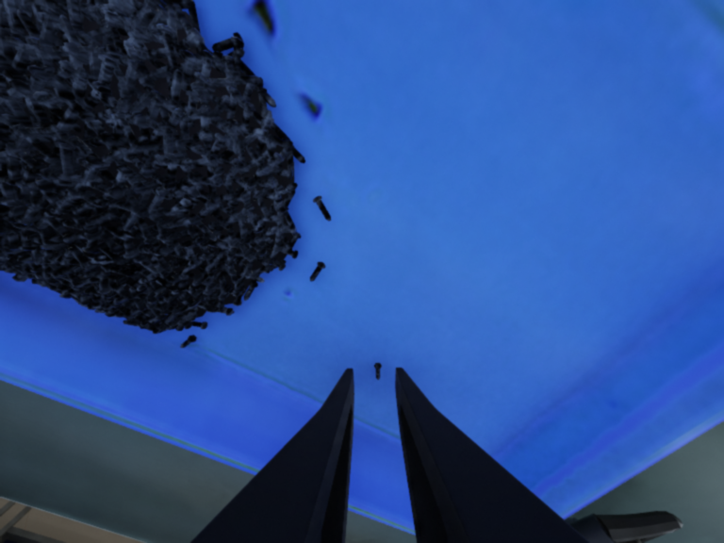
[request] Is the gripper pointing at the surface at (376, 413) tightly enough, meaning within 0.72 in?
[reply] no
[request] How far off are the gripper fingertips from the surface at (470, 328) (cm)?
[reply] The gap is 5.2 cm.
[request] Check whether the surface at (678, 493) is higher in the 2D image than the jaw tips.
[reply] No.
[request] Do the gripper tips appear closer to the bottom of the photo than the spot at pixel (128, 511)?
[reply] No.
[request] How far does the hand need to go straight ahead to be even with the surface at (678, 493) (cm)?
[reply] 1.1 cm in the pointing direction.
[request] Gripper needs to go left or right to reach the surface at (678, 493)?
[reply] The surface at (678, 493)? right.
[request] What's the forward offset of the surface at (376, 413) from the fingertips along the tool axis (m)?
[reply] 0.008 m from the fingertips.
